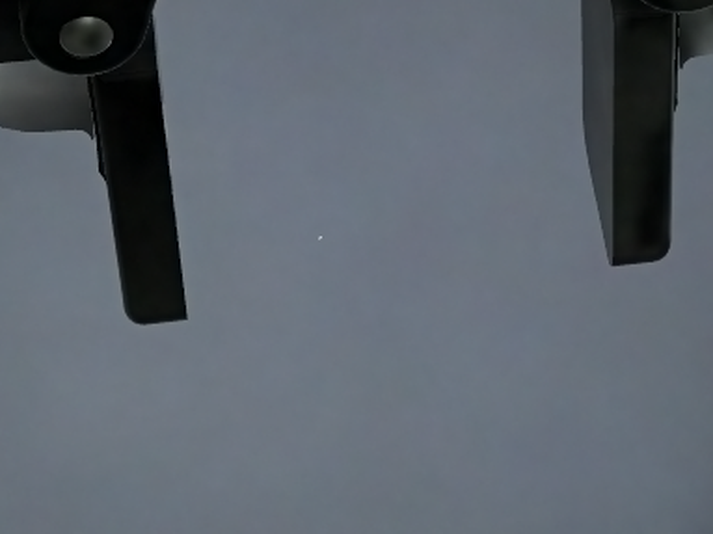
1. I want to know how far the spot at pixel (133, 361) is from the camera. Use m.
About 0.564 m.
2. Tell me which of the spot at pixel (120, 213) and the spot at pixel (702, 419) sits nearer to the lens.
The spot at pixel (120, 213).
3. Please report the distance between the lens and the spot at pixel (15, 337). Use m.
About 0.568 m.
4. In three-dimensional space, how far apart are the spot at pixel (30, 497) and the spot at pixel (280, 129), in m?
About 0.073 m.
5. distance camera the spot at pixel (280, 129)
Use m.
About 0.593 m.
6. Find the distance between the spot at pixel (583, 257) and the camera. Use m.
About 0.574 m.
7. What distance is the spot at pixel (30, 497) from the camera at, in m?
About 0.549 m.
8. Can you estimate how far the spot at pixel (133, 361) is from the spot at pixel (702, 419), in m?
About 0.074 m.
